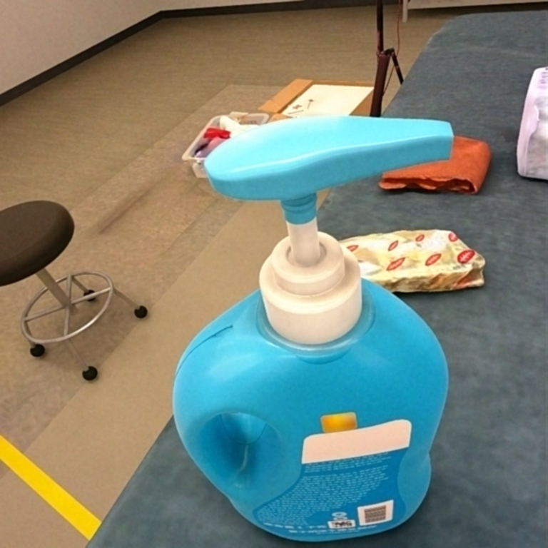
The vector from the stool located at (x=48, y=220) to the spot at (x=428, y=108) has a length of 101 cm.
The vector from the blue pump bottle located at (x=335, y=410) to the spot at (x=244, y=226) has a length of 165 cm.
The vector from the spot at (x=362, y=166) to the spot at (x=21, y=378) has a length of 163 cm.
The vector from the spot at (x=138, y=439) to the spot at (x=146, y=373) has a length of 22 cm.
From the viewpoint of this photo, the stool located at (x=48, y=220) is 115 cm away.
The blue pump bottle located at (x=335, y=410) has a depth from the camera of 15 cm.
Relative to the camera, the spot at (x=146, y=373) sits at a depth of 133 cm.
